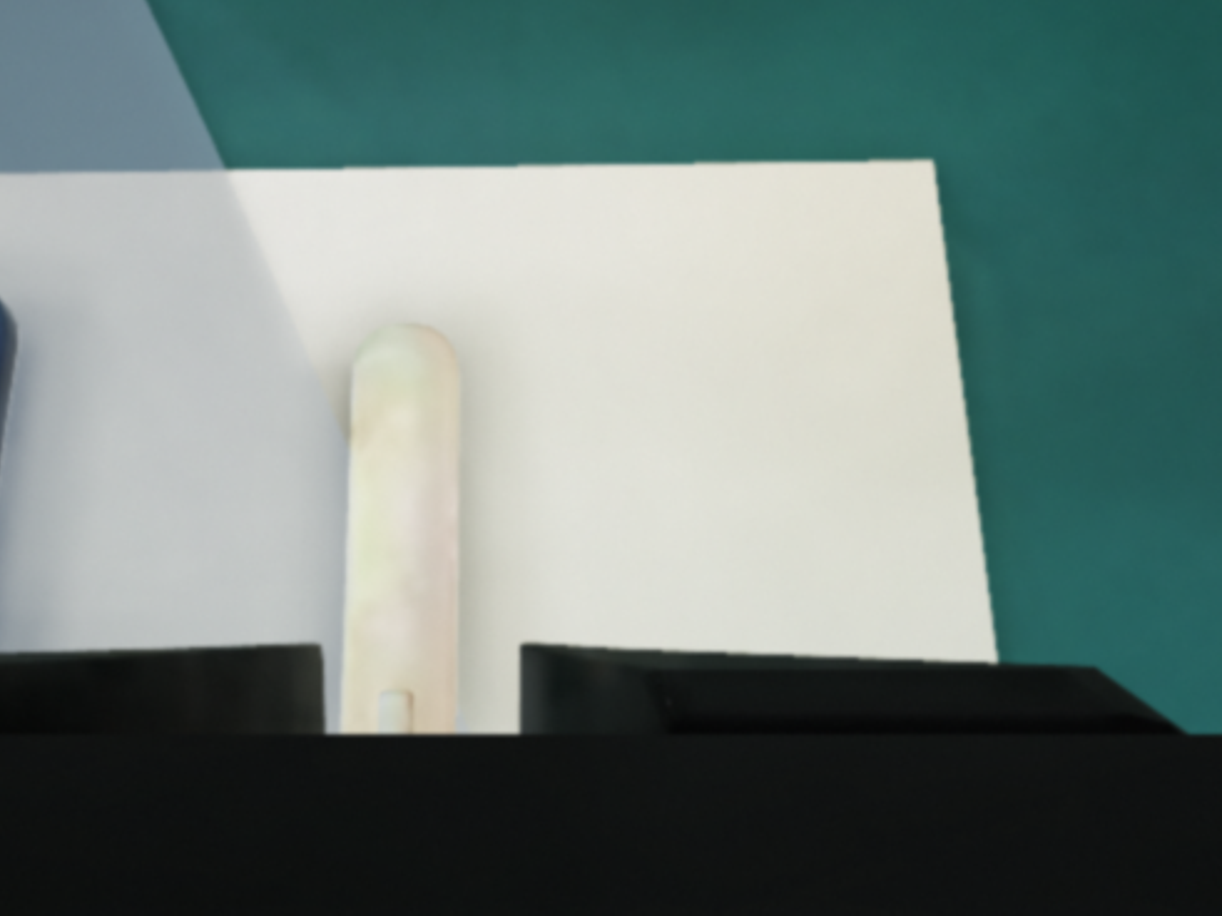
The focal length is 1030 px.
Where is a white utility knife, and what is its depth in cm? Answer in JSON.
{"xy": [389, 588], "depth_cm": 15.3}
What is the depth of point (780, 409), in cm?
17.1
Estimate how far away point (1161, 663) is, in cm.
16.3
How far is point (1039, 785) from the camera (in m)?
0.031
